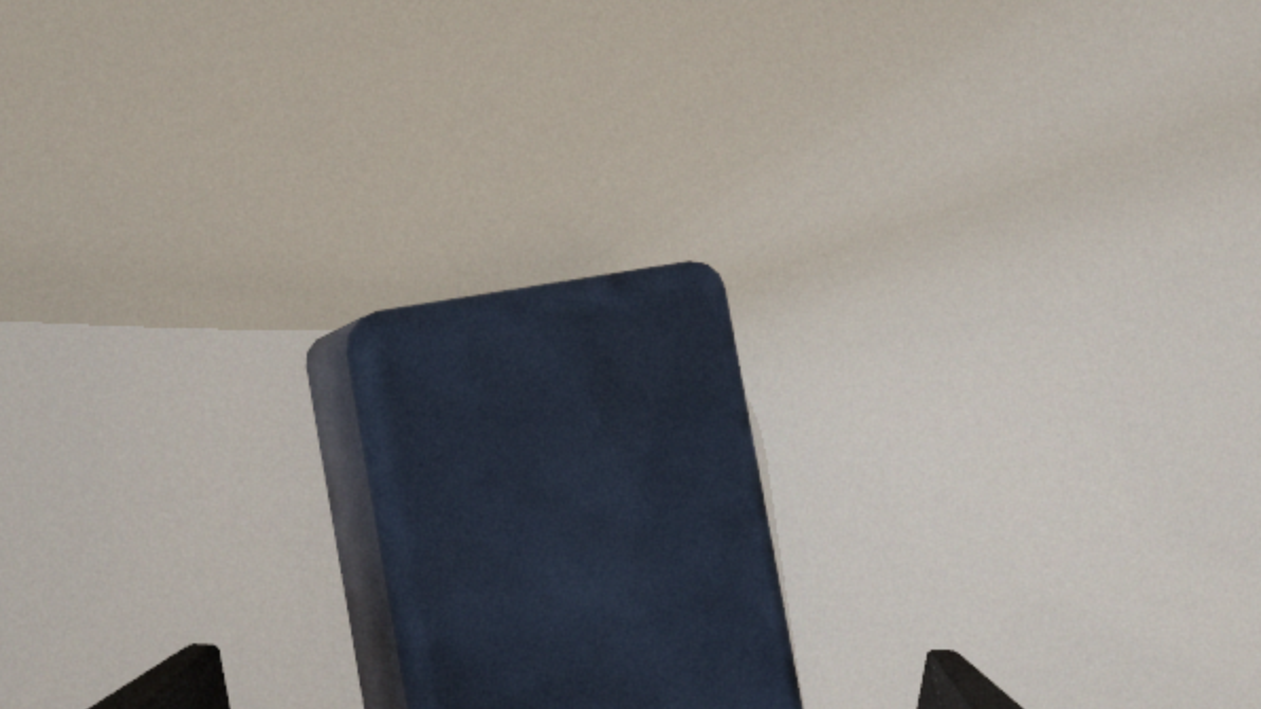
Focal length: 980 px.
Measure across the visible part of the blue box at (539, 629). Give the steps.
Physical size ≈ 5.5 cm
Endpoints: (355, 664), (780, 585)
Size in pixels = sqrt((780 - 355)^2 + (664 - 585)^2) = 432 px
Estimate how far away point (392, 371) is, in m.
0.100
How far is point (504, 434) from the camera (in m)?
0.104
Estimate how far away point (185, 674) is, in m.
0.099
